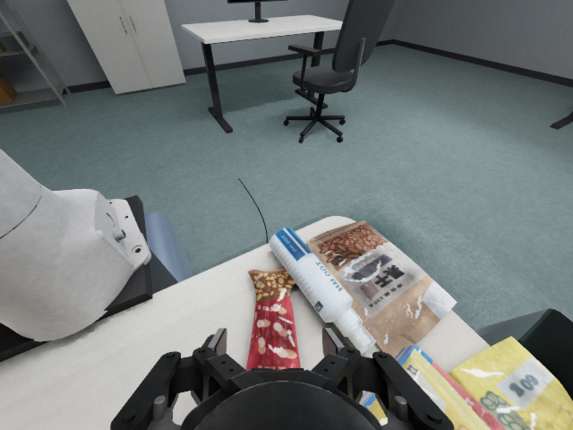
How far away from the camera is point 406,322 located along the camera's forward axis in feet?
0.886

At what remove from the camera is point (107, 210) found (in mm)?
291

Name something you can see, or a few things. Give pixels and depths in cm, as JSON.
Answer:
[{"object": "red snack bag", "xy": [272, 327], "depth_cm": 23.5}]

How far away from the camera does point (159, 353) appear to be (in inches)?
8.95

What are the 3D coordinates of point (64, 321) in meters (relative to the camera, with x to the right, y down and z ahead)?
(-0.251, 0.120, 0.205)

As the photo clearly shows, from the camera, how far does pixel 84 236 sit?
20.3 cm

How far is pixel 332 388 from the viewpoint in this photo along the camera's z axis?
0.331 feet

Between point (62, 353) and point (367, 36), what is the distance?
2.057 meters

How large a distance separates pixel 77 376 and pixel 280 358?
228mm

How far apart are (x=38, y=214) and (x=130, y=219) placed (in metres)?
0.160

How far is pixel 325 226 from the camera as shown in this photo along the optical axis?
0.372 m

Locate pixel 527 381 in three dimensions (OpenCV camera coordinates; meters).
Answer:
(0.251, 0.177, 0.243)

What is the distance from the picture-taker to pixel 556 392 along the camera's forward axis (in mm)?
239

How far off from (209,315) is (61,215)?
0.198m

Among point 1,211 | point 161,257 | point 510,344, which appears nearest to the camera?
point 1,211

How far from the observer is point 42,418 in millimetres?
182

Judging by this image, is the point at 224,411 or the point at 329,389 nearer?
the point at 224,411

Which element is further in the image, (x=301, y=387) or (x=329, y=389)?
(x=329, y=389)
